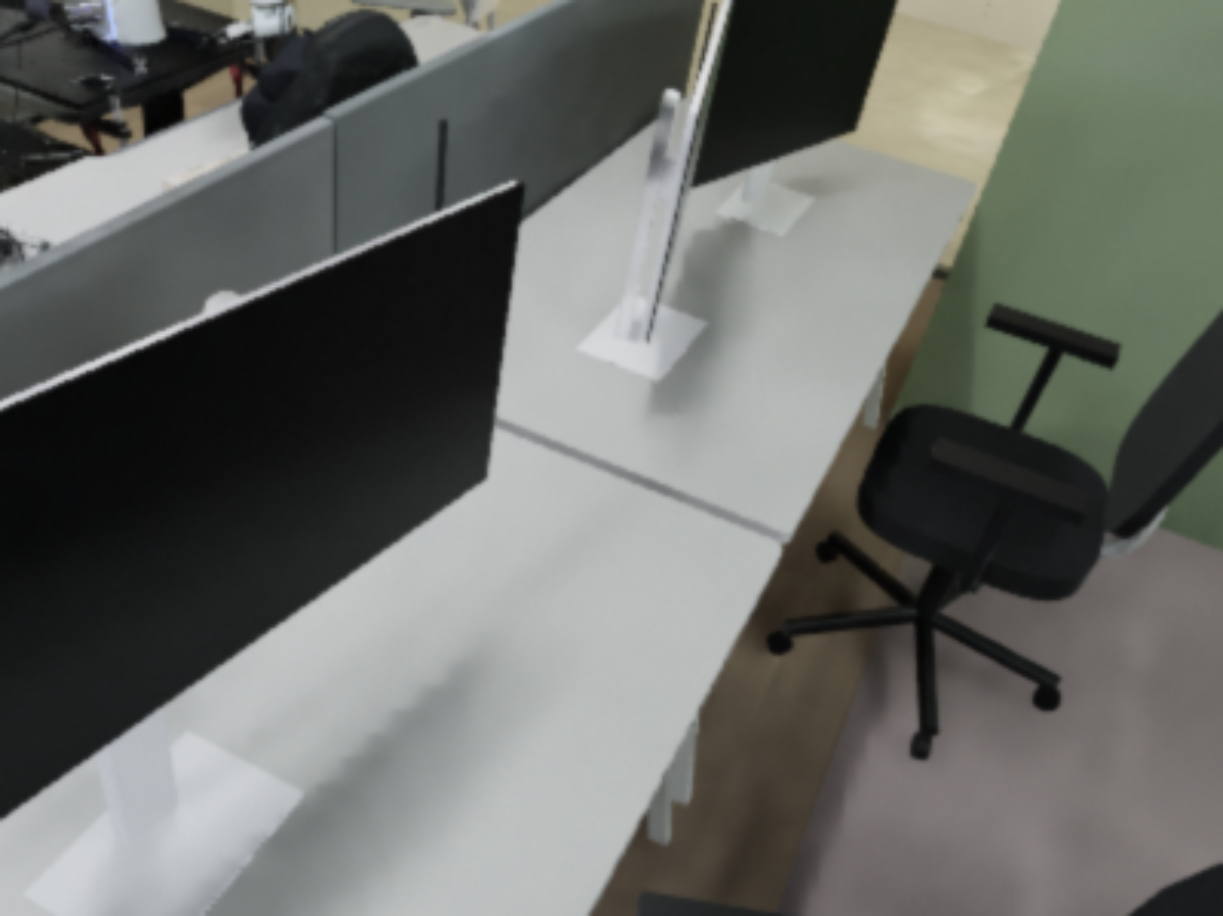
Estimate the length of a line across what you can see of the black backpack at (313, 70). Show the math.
Actual span ≈ 27.4 cm
Edges: (239, 110), (398, 26)
Apparent span = sqrt((398 - 239)^2 + (110 - 26)^2) = 180 px
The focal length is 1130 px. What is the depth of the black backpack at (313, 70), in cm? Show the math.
Depth = focal length * actual span / apparent span = 1130 * 27.4 / 180 = 172.0 cm
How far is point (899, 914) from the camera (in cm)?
204.4
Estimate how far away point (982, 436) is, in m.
2.371
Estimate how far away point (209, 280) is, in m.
1.461
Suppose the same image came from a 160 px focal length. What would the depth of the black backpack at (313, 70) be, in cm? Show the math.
Depth = focal length * actual span / apparent span = 160 * 27.4 / 180 = 24.4 cm
